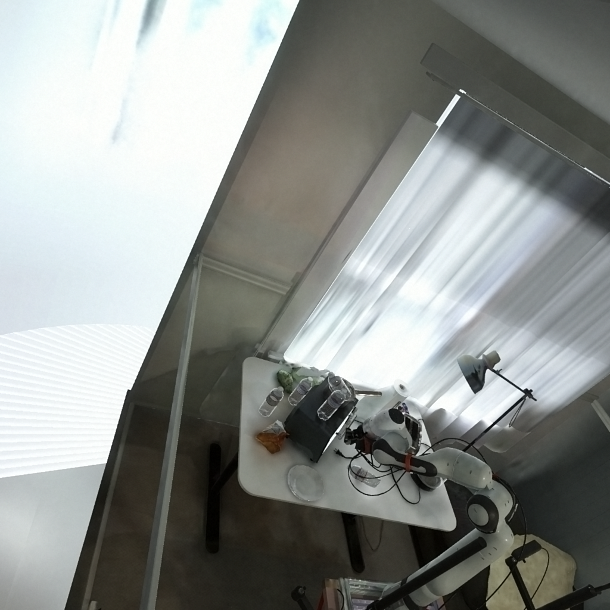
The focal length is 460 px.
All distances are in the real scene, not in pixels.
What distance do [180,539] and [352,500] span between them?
3.115 feet

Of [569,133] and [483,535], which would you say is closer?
[483,535]

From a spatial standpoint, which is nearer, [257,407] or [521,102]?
[521,102]

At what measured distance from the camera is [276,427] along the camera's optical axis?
211.7cm

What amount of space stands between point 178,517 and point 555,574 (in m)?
2.287

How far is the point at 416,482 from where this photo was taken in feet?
7.889

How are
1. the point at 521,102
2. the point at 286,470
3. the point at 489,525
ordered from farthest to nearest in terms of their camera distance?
1. the point at 286,470
2. the point at 521,102
3. the point at 489,525

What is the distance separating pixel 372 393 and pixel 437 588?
903mm

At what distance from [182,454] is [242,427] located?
2.632 ft

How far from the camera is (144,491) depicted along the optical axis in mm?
2468

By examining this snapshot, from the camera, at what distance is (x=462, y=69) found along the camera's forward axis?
1731 millimetres

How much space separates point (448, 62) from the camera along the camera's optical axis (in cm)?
171.3

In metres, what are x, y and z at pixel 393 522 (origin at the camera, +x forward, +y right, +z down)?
(3.114, 0.600, 1.477)

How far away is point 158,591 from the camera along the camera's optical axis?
2163 mm

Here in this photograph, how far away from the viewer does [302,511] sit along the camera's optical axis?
9.330 ft

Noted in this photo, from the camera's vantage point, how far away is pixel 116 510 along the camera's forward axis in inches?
91.81

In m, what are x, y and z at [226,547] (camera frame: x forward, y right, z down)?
(2.460, -0.423, 1.300)
